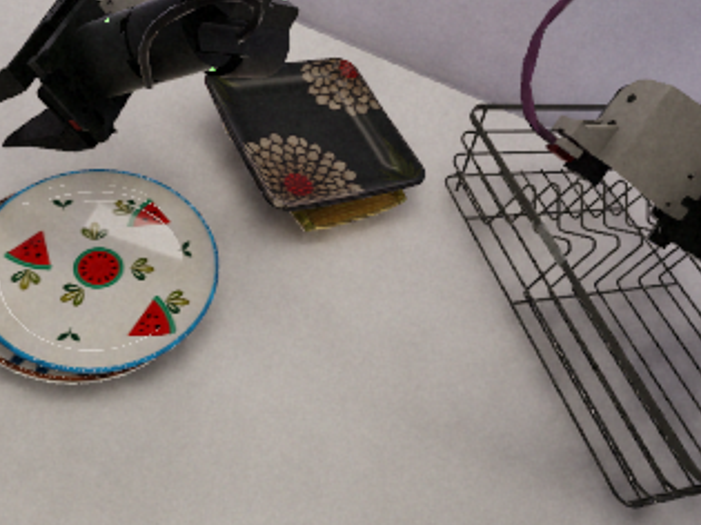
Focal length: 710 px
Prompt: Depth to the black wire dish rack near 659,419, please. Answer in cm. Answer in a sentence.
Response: I'd estimate 56.8 centimetres.

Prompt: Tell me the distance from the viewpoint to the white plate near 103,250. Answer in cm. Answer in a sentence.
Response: That's 59.5 centimetres.

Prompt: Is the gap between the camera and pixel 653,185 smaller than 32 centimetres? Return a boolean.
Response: False

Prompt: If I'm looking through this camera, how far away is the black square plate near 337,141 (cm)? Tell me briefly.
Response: 75.6 centimetres.

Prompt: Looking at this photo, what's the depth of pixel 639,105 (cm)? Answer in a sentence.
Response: It's 42.7 centimetres away.

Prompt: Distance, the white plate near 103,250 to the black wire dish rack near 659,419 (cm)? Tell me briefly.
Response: About 45.9 centimetres, straight-line.

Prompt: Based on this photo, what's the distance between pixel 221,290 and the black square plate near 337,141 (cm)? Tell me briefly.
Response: roughly 22.2 centimetres

